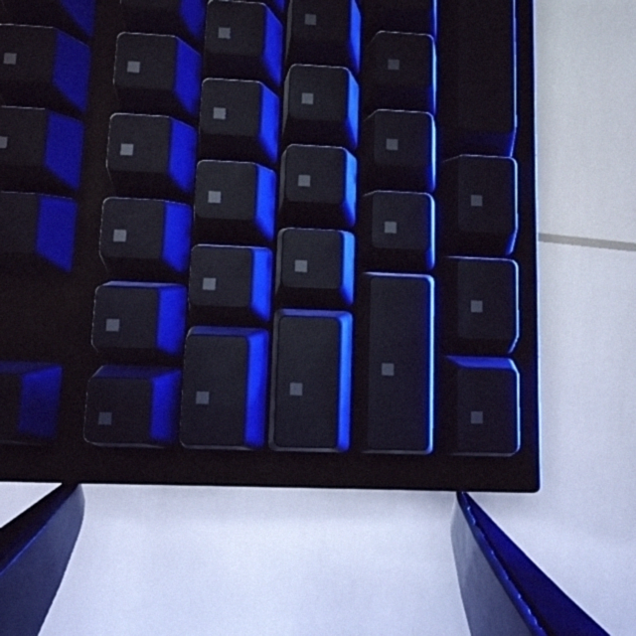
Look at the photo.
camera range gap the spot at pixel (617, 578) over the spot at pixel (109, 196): 0.9 inches
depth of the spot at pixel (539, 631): 2.9 inches
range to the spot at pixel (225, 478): 4.0 inches
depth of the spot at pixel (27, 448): 3.9 inches
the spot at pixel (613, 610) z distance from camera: 5.1 inches
